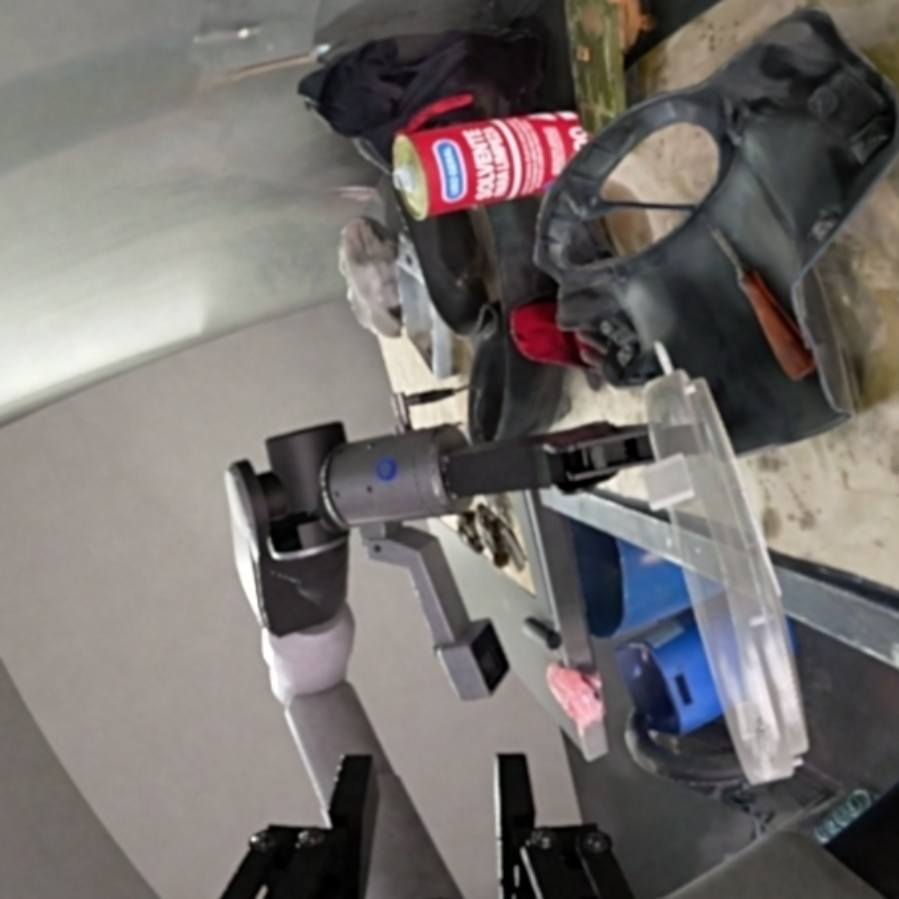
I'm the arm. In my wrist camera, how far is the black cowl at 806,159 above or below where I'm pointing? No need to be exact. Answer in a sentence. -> On the wrist cam picture, the black cowl at 806,159 is away from where the fingers aim, vertically, by 21 cm up.
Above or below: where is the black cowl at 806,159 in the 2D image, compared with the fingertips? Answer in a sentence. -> The black cowl at 806,159 appears above the fingertips in the 2D image.
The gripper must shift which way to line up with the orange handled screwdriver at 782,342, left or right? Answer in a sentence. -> Relative to the end effector, the orange handled screwdriver at 782,342 falls on the right.
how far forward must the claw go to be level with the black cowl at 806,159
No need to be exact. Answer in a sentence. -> The approach-axis offset between the TCP and the black cowl at 806,159 is 24 cm.
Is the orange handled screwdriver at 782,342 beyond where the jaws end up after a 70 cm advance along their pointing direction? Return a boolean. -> false
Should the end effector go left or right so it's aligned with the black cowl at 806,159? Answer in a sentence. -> For alignment with the black cowl at 806,159, the direction of travel is right.
